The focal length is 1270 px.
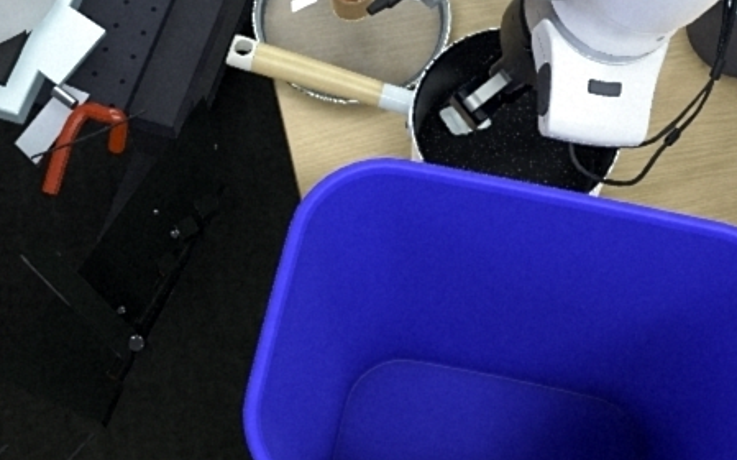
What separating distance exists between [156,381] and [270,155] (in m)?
0.362

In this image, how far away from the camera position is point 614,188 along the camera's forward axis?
1040mm

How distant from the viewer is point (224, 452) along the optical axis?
1.698 metres

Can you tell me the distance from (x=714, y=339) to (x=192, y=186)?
54.1 centimetres

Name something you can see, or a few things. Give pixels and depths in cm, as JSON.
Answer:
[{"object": "blue recycling bin", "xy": [455, 301], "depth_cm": 86.6}]

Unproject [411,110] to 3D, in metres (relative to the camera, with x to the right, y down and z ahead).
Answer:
(0.033, -0.092, 0.976)

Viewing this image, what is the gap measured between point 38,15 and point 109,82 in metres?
0.077

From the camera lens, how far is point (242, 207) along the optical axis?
1.825m

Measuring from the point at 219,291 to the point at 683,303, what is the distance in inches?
42.23

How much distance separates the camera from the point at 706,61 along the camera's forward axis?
1.076 metres

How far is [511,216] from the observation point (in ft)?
2.408

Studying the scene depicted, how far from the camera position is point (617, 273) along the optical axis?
2.533ft

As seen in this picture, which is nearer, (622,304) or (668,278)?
(668,278)

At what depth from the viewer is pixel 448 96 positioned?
1064mm

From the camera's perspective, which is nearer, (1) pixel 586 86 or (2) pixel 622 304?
(1) pixel 586 86

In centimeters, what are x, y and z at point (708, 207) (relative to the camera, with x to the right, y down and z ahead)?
(28.1, -1.8, 103.4)

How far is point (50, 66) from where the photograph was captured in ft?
3.453
